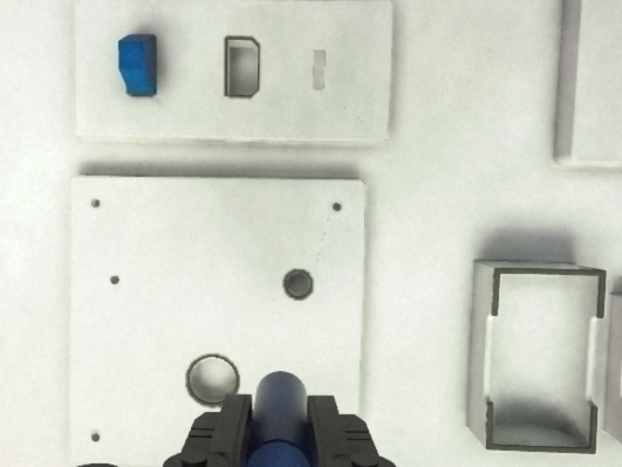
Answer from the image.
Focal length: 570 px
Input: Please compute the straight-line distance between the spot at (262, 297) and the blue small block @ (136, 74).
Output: The distance is about 92 mm.
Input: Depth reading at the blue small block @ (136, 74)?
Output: It's 193 mm away.
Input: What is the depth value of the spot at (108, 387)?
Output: 213 mm or so.
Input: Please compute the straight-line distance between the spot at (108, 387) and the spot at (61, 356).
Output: Best guess: 25 mm.
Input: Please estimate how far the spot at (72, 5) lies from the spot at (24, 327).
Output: roughly 127 mm
